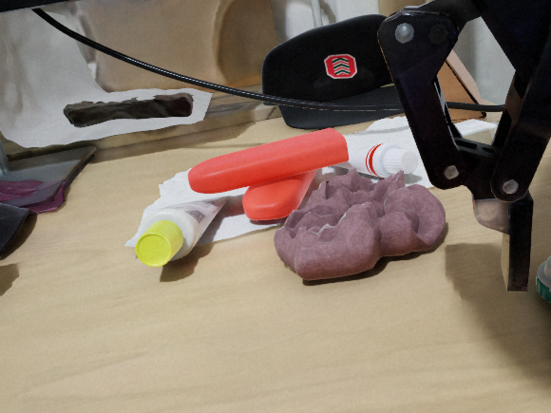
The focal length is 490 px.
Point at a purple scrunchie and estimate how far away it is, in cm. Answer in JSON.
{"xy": [311, 237], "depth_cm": 25.4}
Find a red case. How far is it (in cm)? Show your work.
Position in the image: (255, 167)
Edges: (189, 182), (346, 142)
Span in the image = √((346 − 189)² + (182 − 142)²) = 162 px
Real span ≈ 11.1 cm
Depth = focal length × real span / span in the image = 490 × 11.1 / 162 = 33.6 cm
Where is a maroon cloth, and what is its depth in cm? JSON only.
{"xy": [5, 189], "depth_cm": 48.1}
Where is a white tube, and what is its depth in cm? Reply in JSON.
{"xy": [191, 228], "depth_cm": 29.4}
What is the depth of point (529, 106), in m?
0.147
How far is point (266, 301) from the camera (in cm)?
24.8
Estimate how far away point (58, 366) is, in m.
0.227
